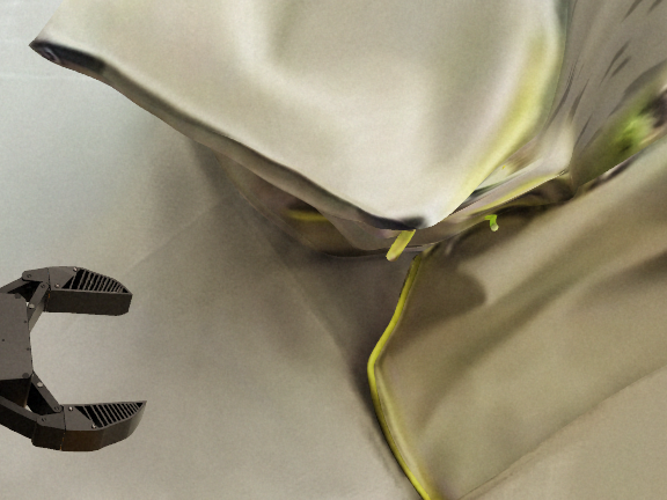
[request] What's the depth of point (221, 51) in this frame? (Unit: cm) Leave out the unit.
[reply] 179
[request] Work out how far point (434, 107) is from the camera's viewpoint. (Unit: cm) Leave out the unit.
[reply] 175
[request] I want to know how far point (212, 127) is from the camera. (Unit: cm) Leave out the unit.
[reply] 176
